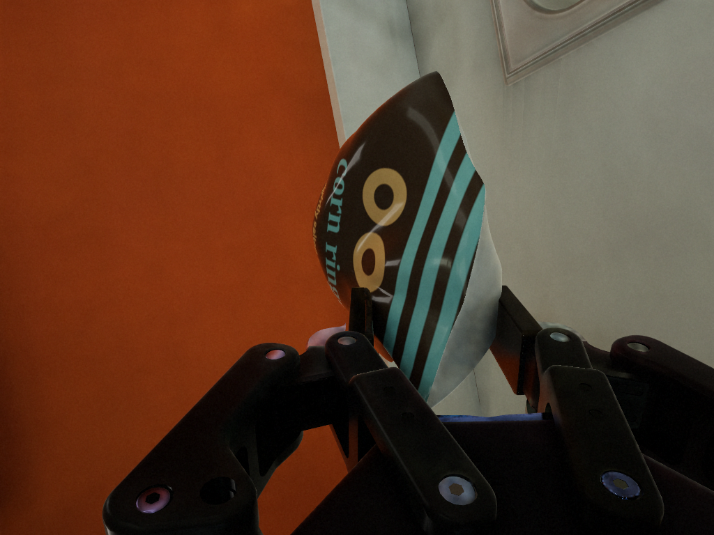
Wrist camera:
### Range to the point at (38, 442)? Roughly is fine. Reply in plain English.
It's roughly 15 inches from the lens.

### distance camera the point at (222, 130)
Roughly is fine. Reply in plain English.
Close to 18 inches.

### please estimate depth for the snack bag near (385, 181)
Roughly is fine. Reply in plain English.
Close to 7 inches.

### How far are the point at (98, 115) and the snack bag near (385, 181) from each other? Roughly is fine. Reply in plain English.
Estimated: 14 inches.

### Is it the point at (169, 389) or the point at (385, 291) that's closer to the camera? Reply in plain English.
Closer: the point at (385, 291)

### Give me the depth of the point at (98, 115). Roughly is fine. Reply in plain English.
I'd estimate 16 inches.

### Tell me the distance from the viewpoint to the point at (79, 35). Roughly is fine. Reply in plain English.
It's 16 inches away.

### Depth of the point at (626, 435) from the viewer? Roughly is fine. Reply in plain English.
It's 3 inches away.

